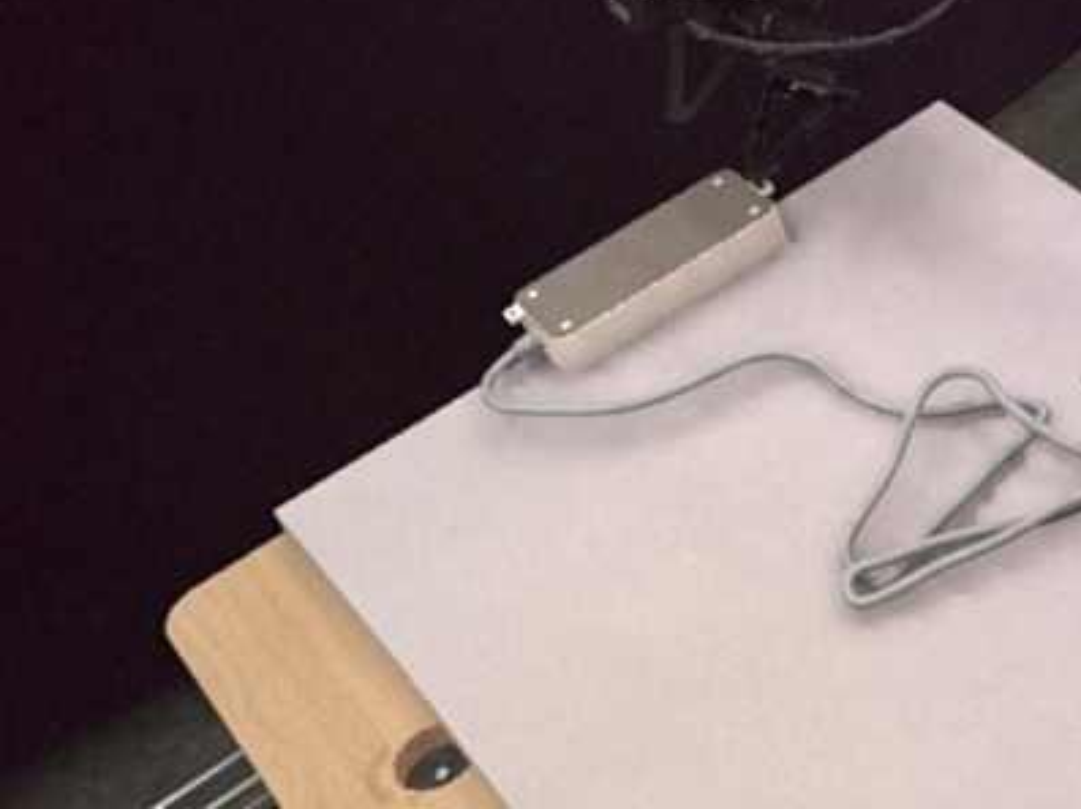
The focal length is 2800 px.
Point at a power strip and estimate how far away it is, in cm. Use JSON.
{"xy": [649, 287], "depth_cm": 171.9}
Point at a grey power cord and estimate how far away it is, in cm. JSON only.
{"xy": [548, 409], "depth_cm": 165.9}
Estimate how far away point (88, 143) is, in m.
2.367
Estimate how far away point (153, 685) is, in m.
2.629
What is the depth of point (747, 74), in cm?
266.8
